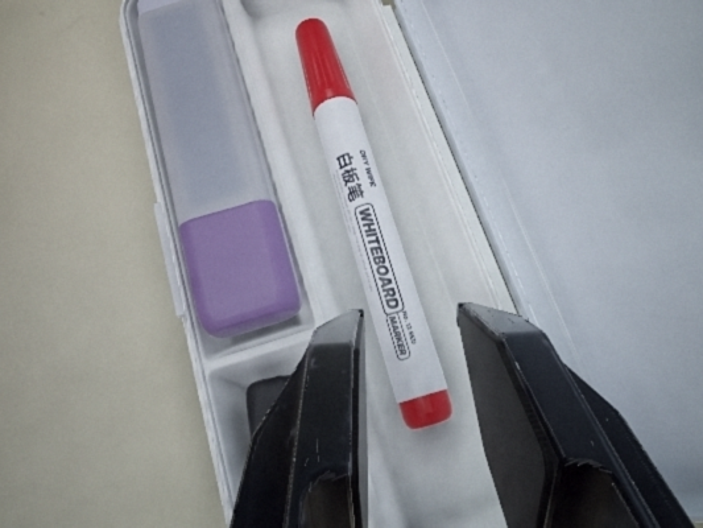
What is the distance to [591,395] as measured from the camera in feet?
0.240

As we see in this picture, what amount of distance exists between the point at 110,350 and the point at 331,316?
7.0 centimetres

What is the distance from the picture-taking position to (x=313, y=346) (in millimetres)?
78

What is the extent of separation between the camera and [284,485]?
63 millimetres

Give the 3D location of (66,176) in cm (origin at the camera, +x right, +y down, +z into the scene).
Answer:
(-9.6, -3.0, 16.8)

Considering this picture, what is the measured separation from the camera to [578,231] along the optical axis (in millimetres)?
127

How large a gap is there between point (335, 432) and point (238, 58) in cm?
13.4

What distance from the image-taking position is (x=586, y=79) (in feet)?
0.400

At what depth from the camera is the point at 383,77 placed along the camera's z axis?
16.5 centimetres

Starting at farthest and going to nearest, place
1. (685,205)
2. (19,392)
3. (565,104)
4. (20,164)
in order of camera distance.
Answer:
1. (20,164)
2. (19,392)
3. (565,104)
4. (685,205)

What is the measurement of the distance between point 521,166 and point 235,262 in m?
0.086

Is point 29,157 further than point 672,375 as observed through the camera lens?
Yes

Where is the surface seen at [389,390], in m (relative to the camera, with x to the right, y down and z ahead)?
(0.012, 0.038, 0.143)

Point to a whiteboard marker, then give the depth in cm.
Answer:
(369,218), 14.1 cm

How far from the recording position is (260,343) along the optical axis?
5.17 inches

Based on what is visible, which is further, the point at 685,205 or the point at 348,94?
the point at 348,94

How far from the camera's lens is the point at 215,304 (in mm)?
124

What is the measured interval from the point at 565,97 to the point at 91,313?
153mm
